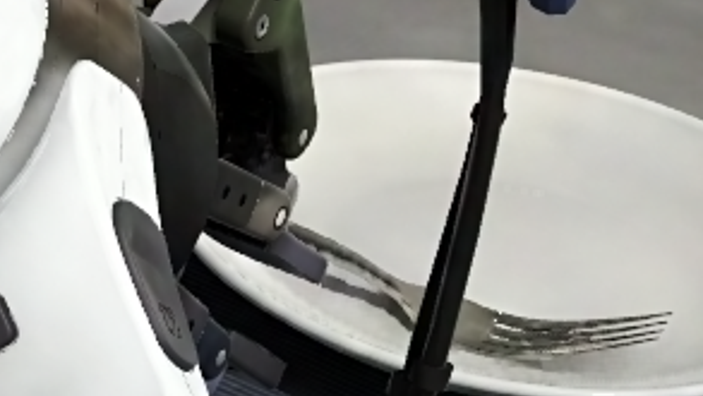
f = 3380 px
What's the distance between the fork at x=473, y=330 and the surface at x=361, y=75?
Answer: 132 mm
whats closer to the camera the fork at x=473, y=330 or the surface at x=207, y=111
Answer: The surface at x=207, y=111
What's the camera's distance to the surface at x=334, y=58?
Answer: 1078 mm
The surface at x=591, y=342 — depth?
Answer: 887 mm
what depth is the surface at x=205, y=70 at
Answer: 707 mm
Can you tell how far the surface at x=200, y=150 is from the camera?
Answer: 664 mm
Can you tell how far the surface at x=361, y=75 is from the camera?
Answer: 1006 mm
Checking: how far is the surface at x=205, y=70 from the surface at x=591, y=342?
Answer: 212 mm
